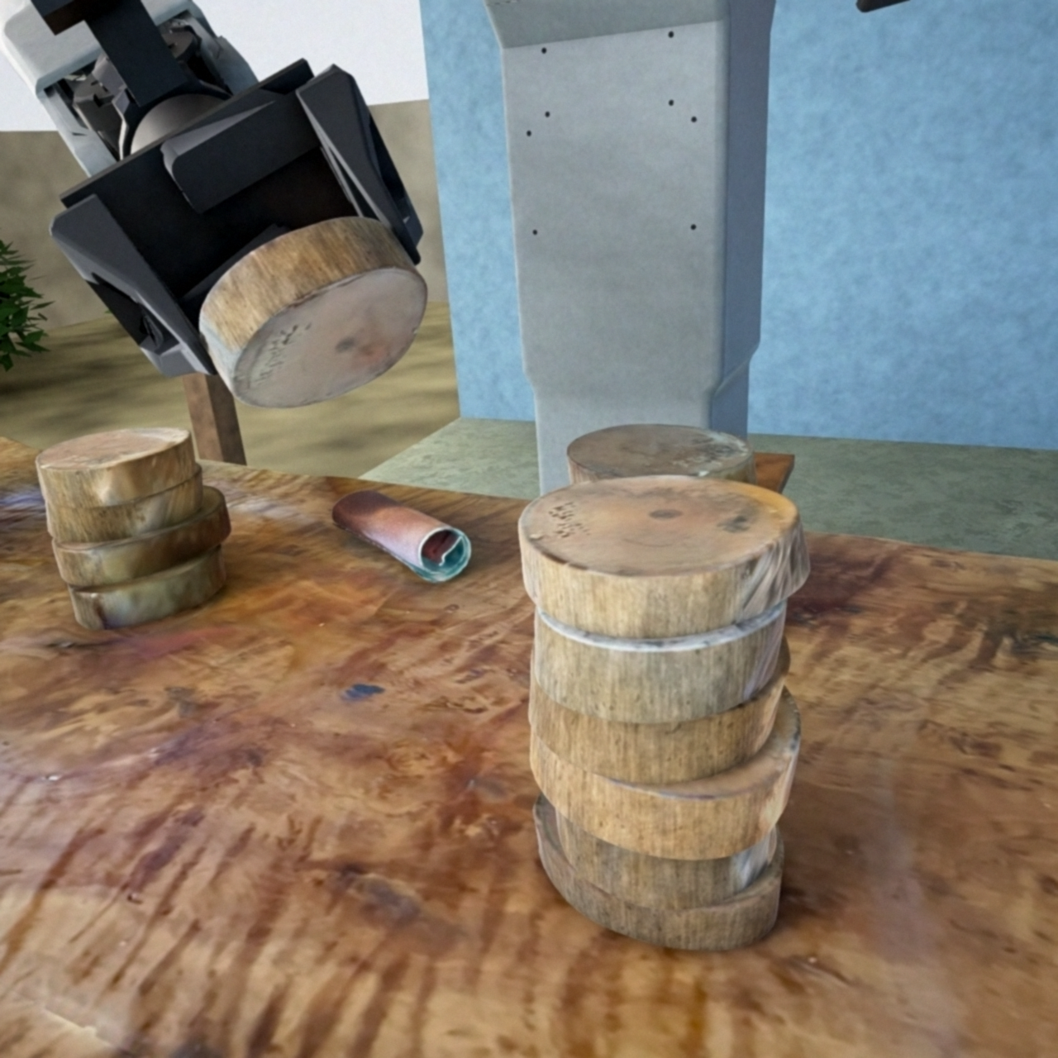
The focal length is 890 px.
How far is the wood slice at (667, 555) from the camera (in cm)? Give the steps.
True span ≈ 7.3 cm
Edges: (522, 567), (806, 545)
Span in the image = √((806 − 522)² + (567 − 545)²) = 285 px
Depth = focal length × true span ÷ span in the image = 890 × 7.3 ÷ 285 = 22.8 cm
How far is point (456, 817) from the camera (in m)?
0.30
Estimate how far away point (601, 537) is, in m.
0.23
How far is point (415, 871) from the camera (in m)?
0.28
